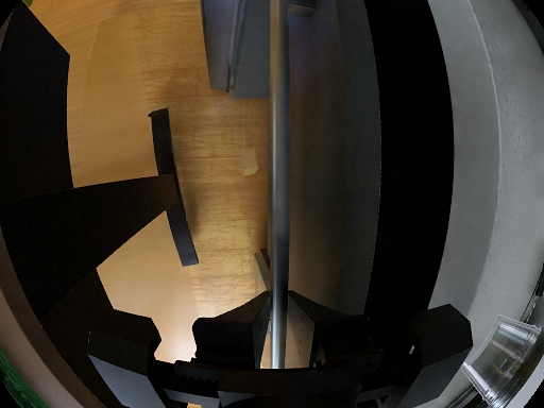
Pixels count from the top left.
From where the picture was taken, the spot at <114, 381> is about 2.4 inches away.
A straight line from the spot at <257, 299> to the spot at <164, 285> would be 40.1 inches long.
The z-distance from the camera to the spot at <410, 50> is 9.9 inches.
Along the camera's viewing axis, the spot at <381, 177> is 10.6 inches out.
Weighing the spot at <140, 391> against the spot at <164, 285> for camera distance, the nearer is the spot at <140, 391>.
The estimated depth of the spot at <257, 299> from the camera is 5.2 inches.
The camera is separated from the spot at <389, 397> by 2.9 inches.
